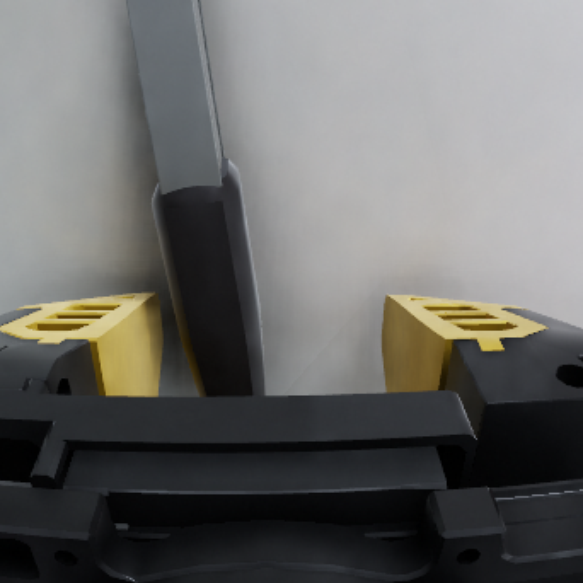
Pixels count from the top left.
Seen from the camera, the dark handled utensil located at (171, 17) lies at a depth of 4 inches.
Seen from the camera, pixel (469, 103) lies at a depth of 6 inches.
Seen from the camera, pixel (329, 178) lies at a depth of 6 inches.
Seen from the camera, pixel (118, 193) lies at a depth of 6 inches.
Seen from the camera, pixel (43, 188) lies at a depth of 6 inches.
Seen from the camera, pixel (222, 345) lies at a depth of 5 inches.
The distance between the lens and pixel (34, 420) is 3 inches.
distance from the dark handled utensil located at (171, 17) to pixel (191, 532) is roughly 3 inches
